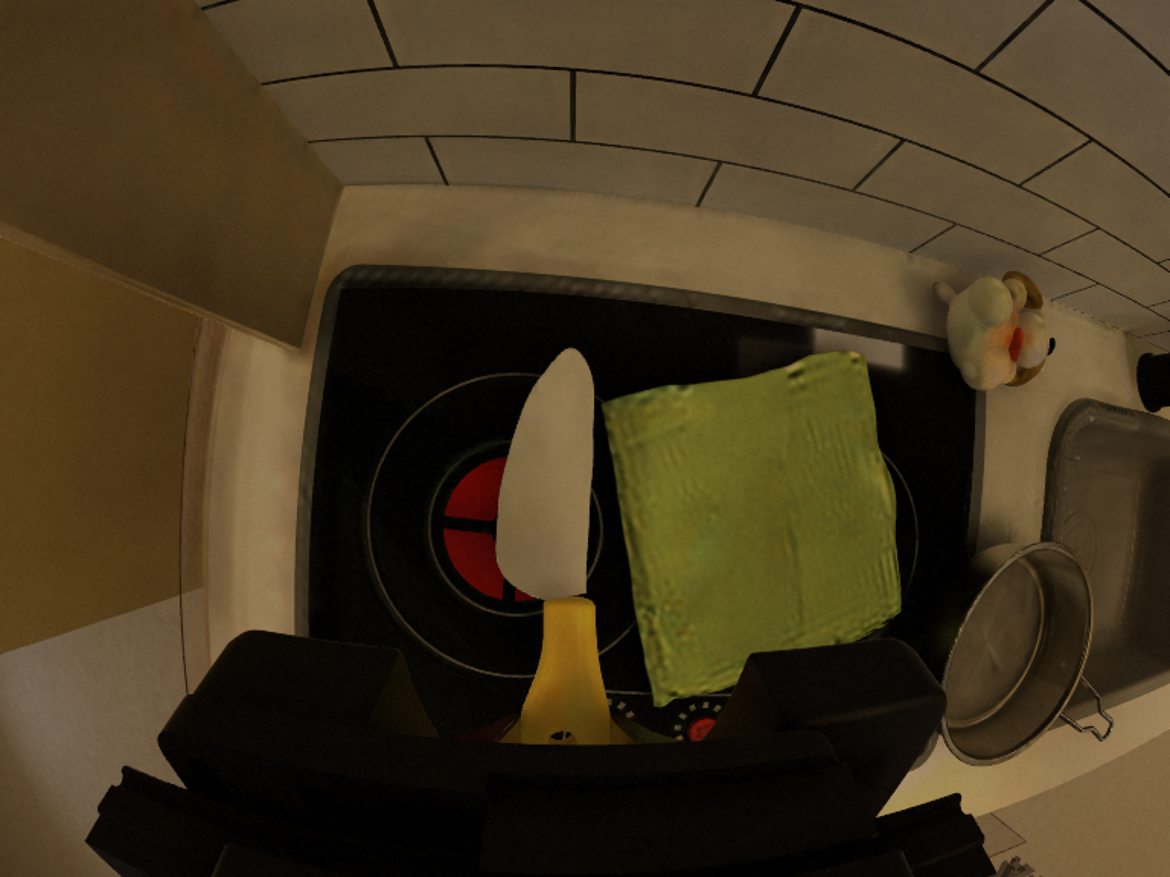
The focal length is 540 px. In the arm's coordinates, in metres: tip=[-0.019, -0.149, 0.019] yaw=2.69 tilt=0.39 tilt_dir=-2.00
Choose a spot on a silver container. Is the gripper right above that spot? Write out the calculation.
Silver container: at (1009, 603)
Going straight down, the gripper lands at: (563, 679)
Error right in the image ≈ 0.201 m
Error up in the image ≈ 0.016 m
Image right, in the arm's axes = (cos(yaw), sin(yaw)) = (cos(2.69), sin(2.69)) = (-0.900, 0.436)
Image up, in the arm's axes = (-sin(yaw), cos(yaw)) = (-0.436, -0.900)
Move = error right × image right + error up × image up = 0.201 × (-0.900, 0.436) + 0.016 × (-0.436, -0.900) = (-0.188, 0.073) m
New position = tip + move = (-0.019, -0.149) + (-0.188, 0.073) = (-0.207, -0.076) m
Distance to move = √((-0.188)² + 0.073²) = 0.202 m
Lined up (within 0.02 m)? 0.202 ≥ 0.02, so no
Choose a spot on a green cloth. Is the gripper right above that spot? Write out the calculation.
Green cloth: at (718, 487)
Going straight down, the gripper lands at: (563, 679)
Error right in the image ≈ 0.051 m
Error up in the image ≈ 0.071 m
Image right, in the arm's axes = (cos(yaw), sin(yaw)) = (cos(2.69), sin(2.69)) = (-0.900, 0.436)
Image up, in the arm's axes = (-sin(yaw), cos(yaw)) = (-0.436, -0.900)
Move = error right × image right + error up × image up = 0.051 × (-0.900, 0.436) + 0.071 × (-0.436, -0.900) = (-0.077, -0.042) m
New position = tip + move = (-0.019, -0.149) + (-0.077, -0.042) = (-0.096, -0.191) m
Distance to move = √((-0.077)² + (-0.042)²) = 0.088 m
Lined up (within 0.02 m)? 0.088 ≥ 0.02, so no
